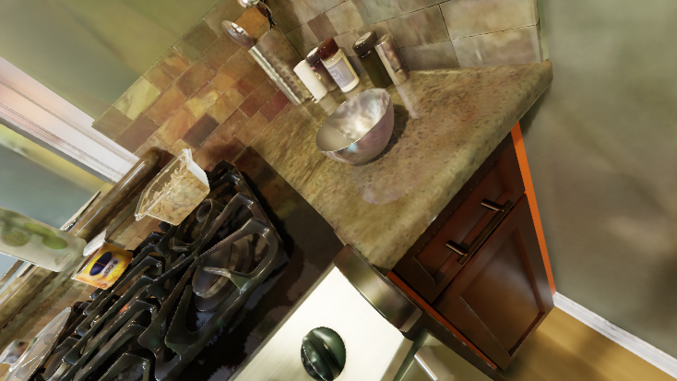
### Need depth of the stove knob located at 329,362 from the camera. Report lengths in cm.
23.7 centimeters

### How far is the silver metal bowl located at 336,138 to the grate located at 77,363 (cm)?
54.1 centimeters

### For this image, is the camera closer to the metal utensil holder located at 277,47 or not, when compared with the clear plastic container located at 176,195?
No

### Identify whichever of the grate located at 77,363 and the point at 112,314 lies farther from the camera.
The point at 112,314

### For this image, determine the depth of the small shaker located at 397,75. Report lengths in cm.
43.9 centimeters

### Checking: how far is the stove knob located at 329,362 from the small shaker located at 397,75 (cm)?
42.4 centimeters

